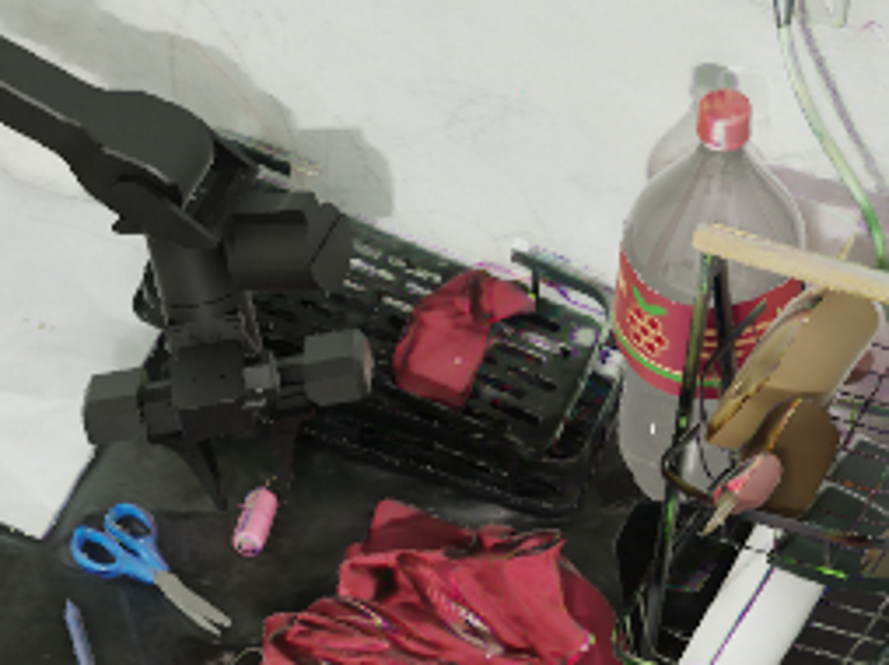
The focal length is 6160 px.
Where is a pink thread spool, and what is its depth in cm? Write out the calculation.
Pixel: (257, 523)
Edge pixels: (250, 556), (260, 486)
Apparent span = √((260 − 250)² + (556 − 486)²) = 71 px
Actual span ≈ 4.9 cm
Depth = focal length × actual span ÷ apparent span = 6160 × 4.9 ÷ 71 = 425.1 cm
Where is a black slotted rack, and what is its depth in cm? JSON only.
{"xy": [568, 320], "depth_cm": 410.8}
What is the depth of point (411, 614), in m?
3.936
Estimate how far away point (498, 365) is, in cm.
409.4
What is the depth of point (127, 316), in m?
4.171
